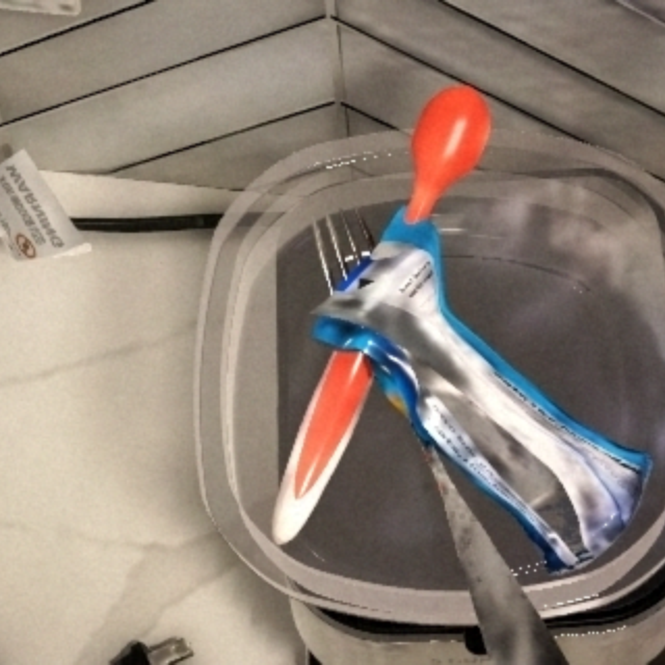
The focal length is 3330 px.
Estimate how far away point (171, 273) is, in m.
1.44
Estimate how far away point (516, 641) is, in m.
1.04
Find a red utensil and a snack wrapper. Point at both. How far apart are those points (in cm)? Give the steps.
Red utensil: at (341, 406), depth ≈ 112.5 cm
Snack wrapper: at (481, 435), depth ≈ 111.7 cm
Gap in the image plane ≈ 4.7 cm
Depth gap = 112.5 - 111.7 = 0.8 cm
Straight-line distance = √(gap in the image plane² + depth gap²) = √(4.7² + 0.8²) = 4.8 cm
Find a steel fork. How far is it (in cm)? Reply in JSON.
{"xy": [508, 607], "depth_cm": 105.2}
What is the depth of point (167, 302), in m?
1.43
